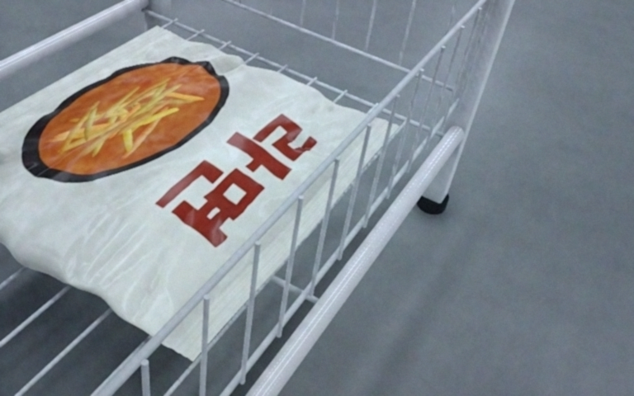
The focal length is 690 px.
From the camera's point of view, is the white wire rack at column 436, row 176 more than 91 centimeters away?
no

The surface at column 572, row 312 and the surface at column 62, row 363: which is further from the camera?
the surface at column 572, row 312

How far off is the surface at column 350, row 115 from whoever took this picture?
40 centimeters

